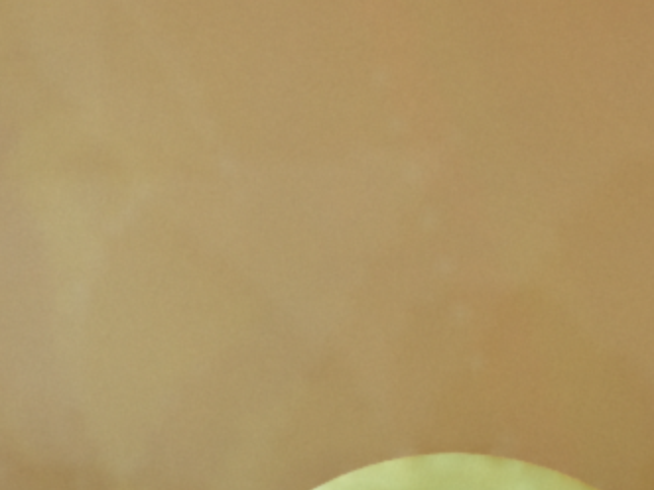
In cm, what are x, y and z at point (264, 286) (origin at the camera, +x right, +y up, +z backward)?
(-1.5, -1.1, -21.5)

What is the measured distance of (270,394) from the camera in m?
0.203

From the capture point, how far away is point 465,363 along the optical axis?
205 mm

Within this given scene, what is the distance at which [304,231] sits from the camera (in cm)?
22.1

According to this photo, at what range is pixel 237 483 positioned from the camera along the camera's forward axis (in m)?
0.194

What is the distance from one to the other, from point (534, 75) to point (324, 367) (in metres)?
0.102

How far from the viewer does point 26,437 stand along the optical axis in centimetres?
20.0

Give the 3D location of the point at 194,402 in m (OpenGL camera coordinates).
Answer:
(-0.032, -0.038, -0.202)

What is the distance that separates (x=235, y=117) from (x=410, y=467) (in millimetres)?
175

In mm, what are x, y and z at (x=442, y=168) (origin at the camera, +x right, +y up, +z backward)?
(31, 20, -228)

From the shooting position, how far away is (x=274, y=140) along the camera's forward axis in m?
0.233

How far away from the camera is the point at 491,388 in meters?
0.202

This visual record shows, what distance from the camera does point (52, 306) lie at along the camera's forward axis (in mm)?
214

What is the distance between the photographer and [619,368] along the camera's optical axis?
20.3 centimetres
